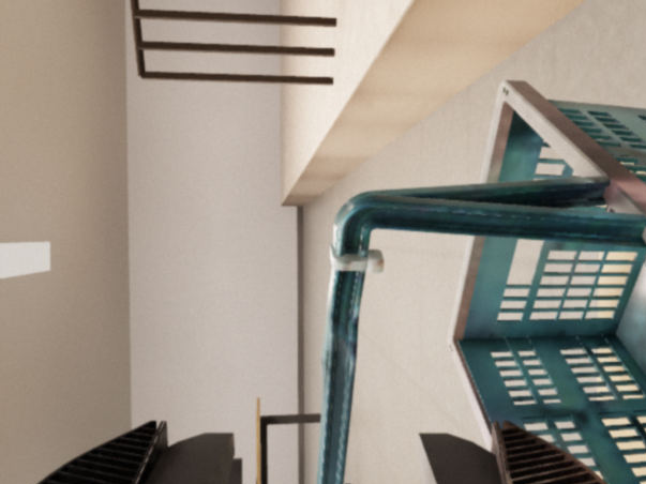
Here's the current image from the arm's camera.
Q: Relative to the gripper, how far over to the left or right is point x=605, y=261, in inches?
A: Right 7.3 inches.
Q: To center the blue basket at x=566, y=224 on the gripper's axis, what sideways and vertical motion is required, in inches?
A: Right 3.4 inches; up 2.4 inches.
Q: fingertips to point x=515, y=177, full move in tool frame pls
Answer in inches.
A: Right 4.4 inches; up 2.6 inches; forward 8.1 inches.
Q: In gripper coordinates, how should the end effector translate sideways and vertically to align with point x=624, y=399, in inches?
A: Right 7.5 inches; down 3.1 inches.
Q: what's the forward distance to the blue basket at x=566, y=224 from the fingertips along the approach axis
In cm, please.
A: 4.1 centimetres.
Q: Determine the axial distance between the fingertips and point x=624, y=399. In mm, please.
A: 200 millimetres.
